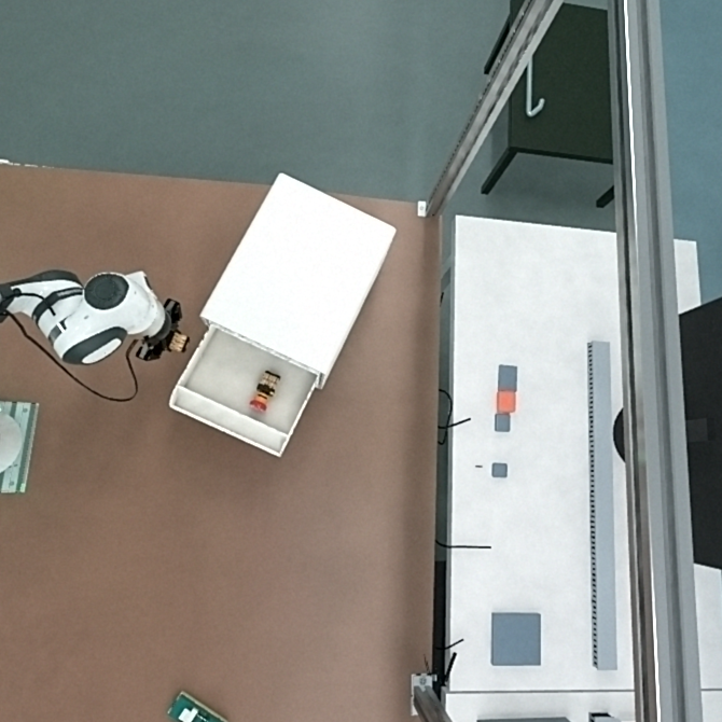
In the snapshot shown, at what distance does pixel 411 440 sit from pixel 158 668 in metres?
0.740

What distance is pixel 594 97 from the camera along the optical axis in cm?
225.4

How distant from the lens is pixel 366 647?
163.5 cm

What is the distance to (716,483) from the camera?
147.6cm

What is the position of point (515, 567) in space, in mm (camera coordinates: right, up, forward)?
(385, -507, 1701)

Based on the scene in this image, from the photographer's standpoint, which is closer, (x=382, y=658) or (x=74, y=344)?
(x=74, y=344)

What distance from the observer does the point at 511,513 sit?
1719 millimetres

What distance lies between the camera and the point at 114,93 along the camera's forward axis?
8.407 ft

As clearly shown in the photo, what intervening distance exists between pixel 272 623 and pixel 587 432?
0.901 m

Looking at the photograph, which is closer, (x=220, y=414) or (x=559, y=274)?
(x=220, y=414)

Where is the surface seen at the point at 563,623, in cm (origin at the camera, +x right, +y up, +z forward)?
(49.9, -64.1, 169.1)

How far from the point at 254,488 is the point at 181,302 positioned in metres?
0.487

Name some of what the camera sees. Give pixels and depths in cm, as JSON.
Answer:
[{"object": "white storage container", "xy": [307, 243], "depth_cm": 146.9}]

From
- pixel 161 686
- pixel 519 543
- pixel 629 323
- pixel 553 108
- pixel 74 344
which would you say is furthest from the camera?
pixel 553 108

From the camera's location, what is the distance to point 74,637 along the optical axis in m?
1.589

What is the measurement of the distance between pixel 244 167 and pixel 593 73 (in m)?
1.322

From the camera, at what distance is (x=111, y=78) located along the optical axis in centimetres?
257.0

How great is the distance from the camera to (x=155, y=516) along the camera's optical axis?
5.378 feet
